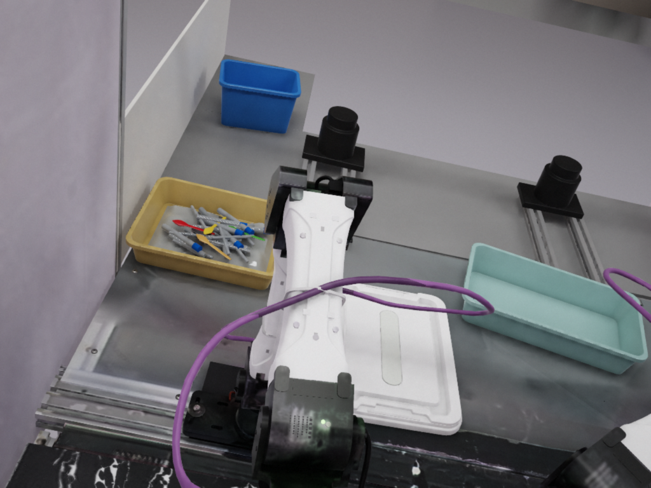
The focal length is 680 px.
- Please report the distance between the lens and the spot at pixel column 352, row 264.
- 129cm
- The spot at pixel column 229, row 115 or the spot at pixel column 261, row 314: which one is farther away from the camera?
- The spot at pixel column 229, row 115
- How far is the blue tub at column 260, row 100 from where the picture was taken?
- 157cm
